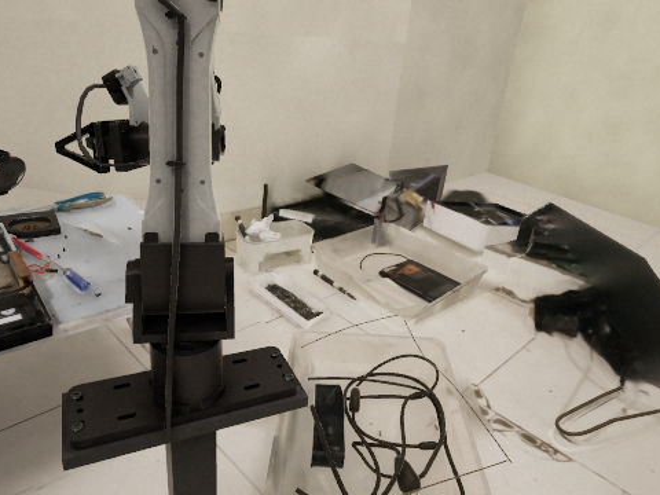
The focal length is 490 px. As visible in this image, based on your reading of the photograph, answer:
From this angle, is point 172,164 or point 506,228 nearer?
point 172,164

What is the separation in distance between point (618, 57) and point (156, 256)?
6.878 feet

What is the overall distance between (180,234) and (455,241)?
131.1 centimetres

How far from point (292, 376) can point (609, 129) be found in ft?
6.505

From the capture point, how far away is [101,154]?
63.8 centimetres

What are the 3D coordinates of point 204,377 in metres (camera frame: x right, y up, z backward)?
(-0.108, -0.111, -0.419)

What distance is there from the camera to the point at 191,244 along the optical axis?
15.51 inches

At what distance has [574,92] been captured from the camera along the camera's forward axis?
6.753ft

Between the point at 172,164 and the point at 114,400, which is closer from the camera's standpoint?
the point at 172,164

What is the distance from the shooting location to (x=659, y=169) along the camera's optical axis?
1.871 m

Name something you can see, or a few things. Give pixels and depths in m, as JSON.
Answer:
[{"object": "pliers", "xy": [79, 202], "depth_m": 0.869}, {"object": "black laptop fan", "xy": [41, 224], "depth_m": 0.797}, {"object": "translucent plastic box", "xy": [399, 301], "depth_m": 1.209}, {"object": "white container", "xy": [301, 238], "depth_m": 1.297}]

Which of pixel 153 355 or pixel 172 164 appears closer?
pixel 172 164

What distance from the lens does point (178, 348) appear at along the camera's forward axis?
1.340 ft

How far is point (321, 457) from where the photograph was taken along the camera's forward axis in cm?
72.5

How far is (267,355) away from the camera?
50.5cm

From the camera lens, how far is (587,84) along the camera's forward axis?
79.15 inches

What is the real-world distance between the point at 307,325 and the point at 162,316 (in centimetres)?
65.3

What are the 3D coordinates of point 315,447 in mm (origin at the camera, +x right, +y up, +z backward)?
(-22, -296, -726)
